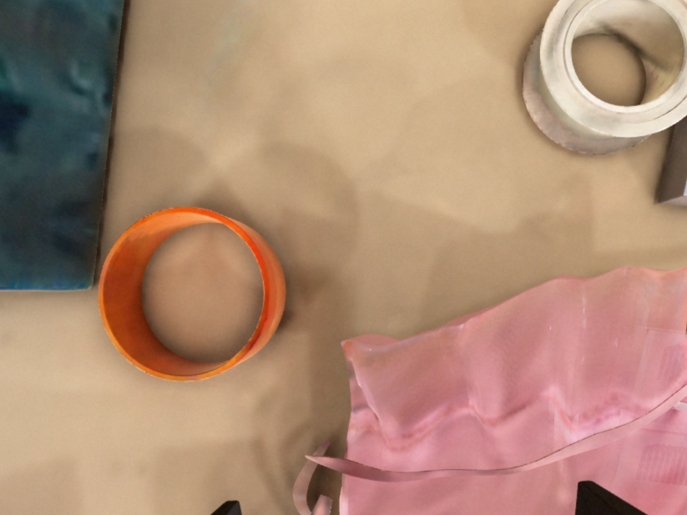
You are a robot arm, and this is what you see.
Q1. Measure how far the orange ring at (128,321) and the white spool at (626,12) are from each other. Answer in centimetres. Just the number.
A1. 19.8

Q2. How far would I have to move to get from the surface at (498,62) to the surface at (340,51) in a straight line, in centimetres? Just the number.
A2. 5.8

Q3. Distance from camera to the orange ring at (128,321): does it exceed 20 cm?
A3. No

Q4. I need the actual distance from the surface at (419,239) to the surface at (493,166), not the on-screen one. Answer in centimetres. Just the number.
A4. 3.8

Q5. Where along the depth axis is the white spool at (626,12), counting from the camera, in centimetres? Just the number.
A5. 13.0

Q6. how far away is the surface at (207,320) from the surface at (391,176)
Answer in centimetres. Just the number.
A6. 8.6

Q7. distance from camera to the surface at (340,51), in centimetres? Just the number.
A7. 15.3

